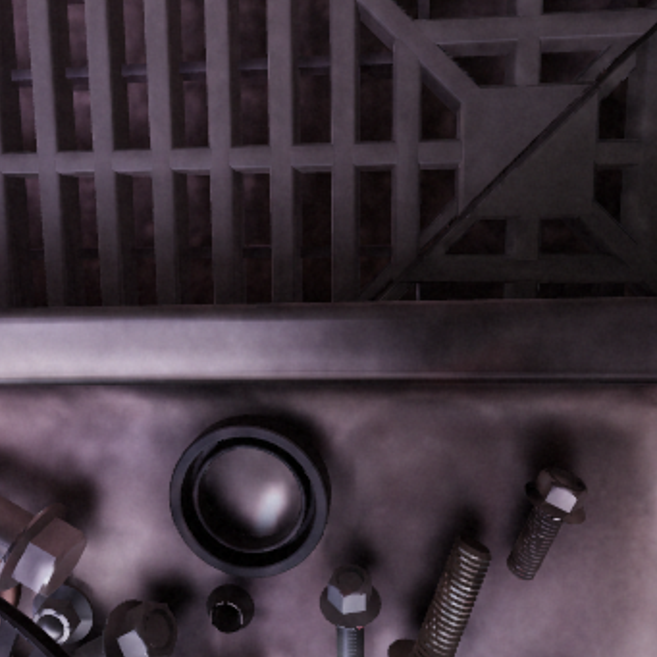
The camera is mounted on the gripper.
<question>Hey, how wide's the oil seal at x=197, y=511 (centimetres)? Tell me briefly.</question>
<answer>Something like 3.4 cm.</answer>
